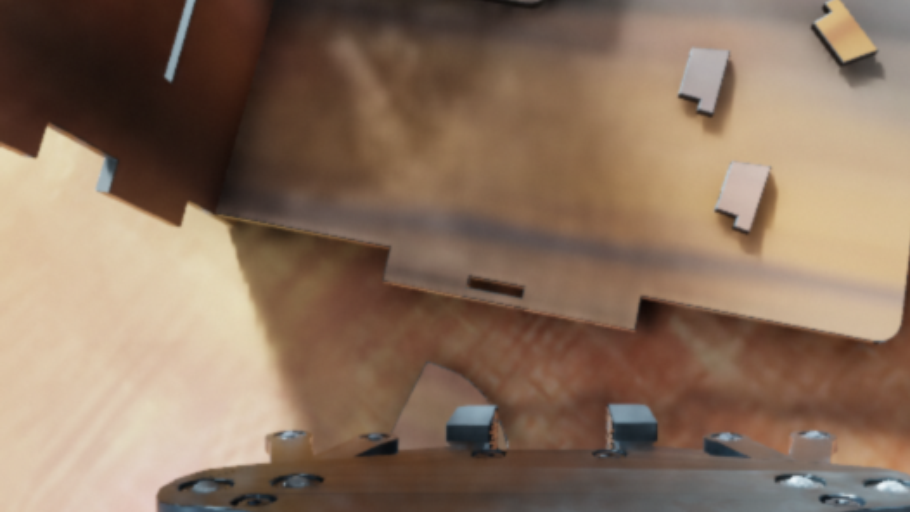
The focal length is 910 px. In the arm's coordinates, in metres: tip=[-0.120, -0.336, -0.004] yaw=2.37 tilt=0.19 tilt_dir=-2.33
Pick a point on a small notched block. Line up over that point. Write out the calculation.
Small notched block: pixel (710, 64)
Spot straight below the gripper: (553, 443)
Gap right in the picture ≈ 0.039 m
Gap up in the picture ≈ 0.093 m
Picture right, in the arm's axes = (cos(yaw), sin(yaw)) = (cos(2.37), sin(2.37)) = (-0.717, 0.697)
Picture up, in the arm's axes = (-sin(yaw), cos(yaw)) = (-0.697, -0.717)
Move = gap right * picture right + gap up * picture up = 0.039 * (-0.717, 0.697) + 0.093 * (-0.697, -0.717) = (-0.093, -0.039) m
Target = tip + move = (-0.120, -0.336) + (-0.093, -0.039) = (-0.213, -0.375) m
Length of the move = sqrt((-0.093)^2 + (-0.039)^2) = 0.101 m
Lined up before the move (within 0.02 m)? 0.101 >= 0.02, so no
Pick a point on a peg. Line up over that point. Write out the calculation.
Peg: pixel (741, 180)
Spot straight below the gripper: (553, 443)
Gap right in the picture ≈ 0.045 m
Gap up in the picture ≈ 0.062 m
Picture right, in the arm's axes = (cos(yaw), sin(yaw)) = (cos(2.37), sin(2.37)) = (-0.717, 0.697)
Picture up, in the arm's axes = (-sin(yaw), cos(yaw)) = (-0.697, -0.717)
Move = gap right * picture right + gap up * picture up = 0.045 * (-0.717, 0.697) + 0.062 * (-0.697, -0.717) = (-0.075, -0.013) m
Target = tip + move = (-0.120, -0.336) + (-0.075, -0.013) = (-0.195, -0.349) m
Length of the move = sqrt((-0.075)^2 + (-0.013)^2) = 0.076 m
Lined up before the move (within 0.02 m)? 0.076 >= 0.02, so no
